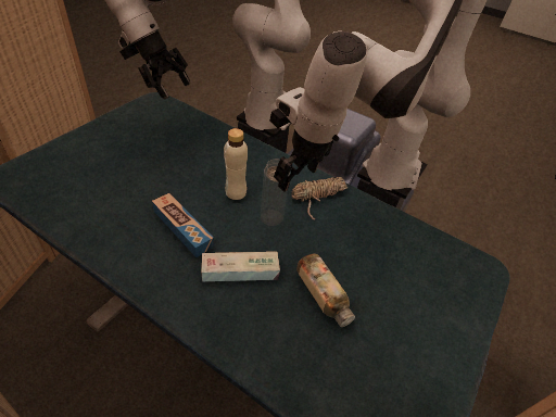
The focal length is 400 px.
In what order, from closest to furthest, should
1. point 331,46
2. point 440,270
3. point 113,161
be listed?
point 331,46
point 440,270
point 113,161

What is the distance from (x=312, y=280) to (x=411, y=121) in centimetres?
54.0

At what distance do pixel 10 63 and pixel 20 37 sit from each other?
3.81 inches

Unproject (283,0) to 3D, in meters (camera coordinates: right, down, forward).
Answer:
(0.017, -0.603, 1.154)

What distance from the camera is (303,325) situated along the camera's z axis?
913 mm

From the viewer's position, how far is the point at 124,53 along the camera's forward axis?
1102 mm

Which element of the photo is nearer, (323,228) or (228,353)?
(228,353)

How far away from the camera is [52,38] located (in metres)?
1.492

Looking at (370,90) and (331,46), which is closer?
(331,46)

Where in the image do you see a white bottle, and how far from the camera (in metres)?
(237, 150), 1.049 metres

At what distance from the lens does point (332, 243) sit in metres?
1.092

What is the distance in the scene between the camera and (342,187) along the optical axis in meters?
1.217

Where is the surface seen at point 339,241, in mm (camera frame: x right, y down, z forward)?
(170, 92, 1100)

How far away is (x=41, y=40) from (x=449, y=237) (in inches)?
60.97

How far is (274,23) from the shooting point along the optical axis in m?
1.181

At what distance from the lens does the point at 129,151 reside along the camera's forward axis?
129.0cm

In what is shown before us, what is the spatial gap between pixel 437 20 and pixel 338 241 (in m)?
0.598

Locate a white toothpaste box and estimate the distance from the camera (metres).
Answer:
(253, 264), 0.970 metres

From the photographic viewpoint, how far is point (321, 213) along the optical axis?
1171mm
